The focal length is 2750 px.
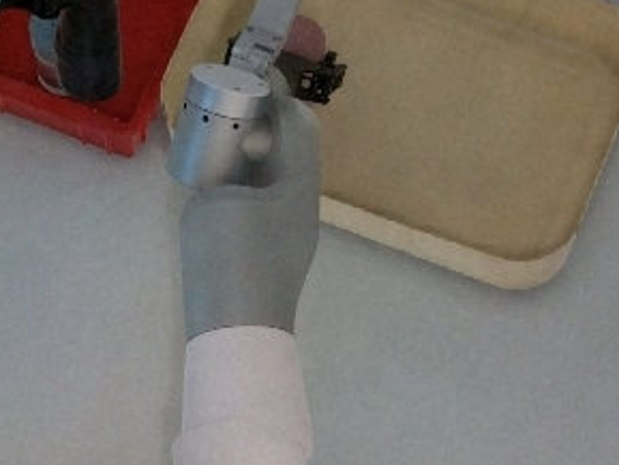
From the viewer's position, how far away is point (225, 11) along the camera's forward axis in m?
2.302

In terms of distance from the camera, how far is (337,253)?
2.229 meters

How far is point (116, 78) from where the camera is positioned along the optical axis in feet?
6.997

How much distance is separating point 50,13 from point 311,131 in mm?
212

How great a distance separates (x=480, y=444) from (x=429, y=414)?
4.7 cm

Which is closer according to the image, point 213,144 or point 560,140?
point 213,144

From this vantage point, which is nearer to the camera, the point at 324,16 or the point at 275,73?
the point at 275,73

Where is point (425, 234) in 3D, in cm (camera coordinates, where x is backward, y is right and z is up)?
(-214.8, 9.0, -0.2)

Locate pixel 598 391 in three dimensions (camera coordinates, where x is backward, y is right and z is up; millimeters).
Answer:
(-2185, 228, -125)

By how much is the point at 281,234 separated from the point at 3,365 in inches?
14.58

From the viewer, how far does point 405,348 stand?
2.197 metres

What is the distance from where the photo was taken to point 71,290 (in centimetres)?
221.3

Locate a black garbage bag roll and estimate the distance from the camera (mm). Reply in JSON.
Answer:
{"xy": [88, 61], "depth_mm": 2104}

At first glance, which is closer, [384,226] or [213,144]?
[213,144]

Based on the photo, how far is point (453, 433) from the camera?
7.115 feet

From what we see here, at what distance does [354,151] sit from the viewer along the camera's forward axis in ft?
7.417

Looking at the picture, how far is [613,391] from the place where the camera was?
2.185 meters

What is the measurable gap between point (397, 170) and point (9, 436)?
38.4 cm
